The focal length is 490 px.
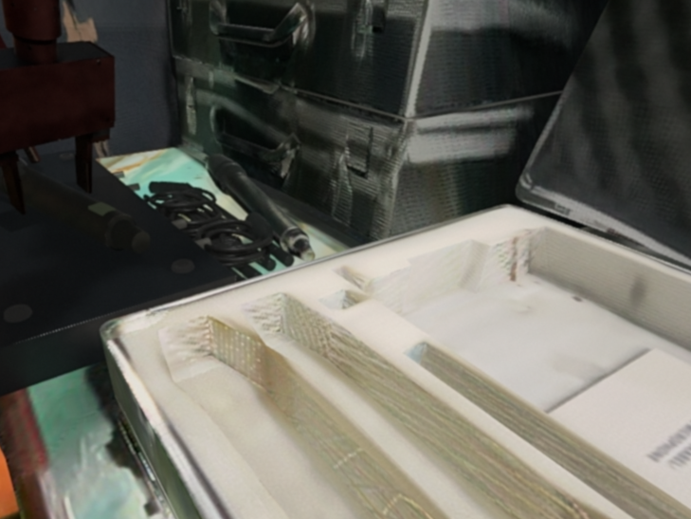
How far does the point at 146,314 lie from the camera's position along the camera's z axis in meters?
0.347

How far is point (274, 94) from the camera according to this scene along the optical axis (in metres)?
0.693

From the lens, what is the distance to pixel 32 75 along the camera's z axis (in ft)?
1.396

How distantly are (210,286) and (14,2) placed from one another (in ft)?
0.926

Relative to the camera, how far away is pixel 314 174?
0.669 m

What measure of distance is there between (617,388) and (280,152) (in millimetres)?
469

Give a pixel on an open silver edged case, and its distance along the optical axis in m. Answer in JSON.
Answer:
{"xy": [679, 114], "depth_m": 0.511}

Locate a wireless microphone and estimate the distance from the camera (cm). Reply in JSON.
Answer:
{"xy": [46, 193], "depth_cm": 49.8}

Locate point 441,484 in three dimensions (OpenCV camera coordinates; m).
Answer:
(0.056, 0.136, 0.291)

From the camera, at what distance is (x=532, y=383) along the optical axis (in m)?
0.409

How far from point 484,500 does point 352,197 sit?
407 millimetres

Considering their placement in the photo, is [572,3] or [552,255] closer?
[552,255]

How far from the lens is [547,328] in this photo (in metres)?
0.483

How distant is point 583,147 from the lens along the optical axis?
556 millimetres

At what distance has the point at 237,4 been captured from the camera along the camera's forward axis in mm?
711

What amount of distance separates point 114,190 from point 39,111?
179mm

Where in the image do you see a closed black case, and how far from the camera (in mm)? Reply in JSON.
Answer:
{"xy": [520, 34], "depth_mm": 592}

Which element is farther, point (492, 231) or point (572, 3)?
point (572, 3)

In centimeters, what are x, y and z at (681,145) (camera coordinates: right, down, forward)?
(28.4, -9.2, 50.7)

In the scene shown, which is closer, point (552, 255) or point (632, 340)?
point (632, 340)
